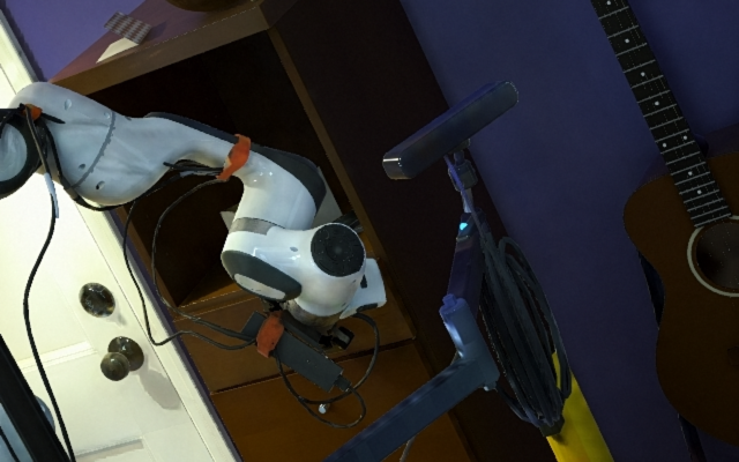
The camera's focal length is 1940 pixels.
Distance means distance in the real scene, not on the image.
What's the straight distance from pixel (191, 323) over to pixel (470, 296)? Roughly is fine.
3 feet
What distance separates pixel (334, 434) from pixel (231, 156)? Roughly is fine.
2 feet
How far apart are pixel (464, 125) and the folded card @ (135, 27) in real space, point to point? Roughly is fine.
3 feet
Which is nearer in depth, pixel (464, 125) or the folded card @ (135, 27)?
Pixel (464, 125)
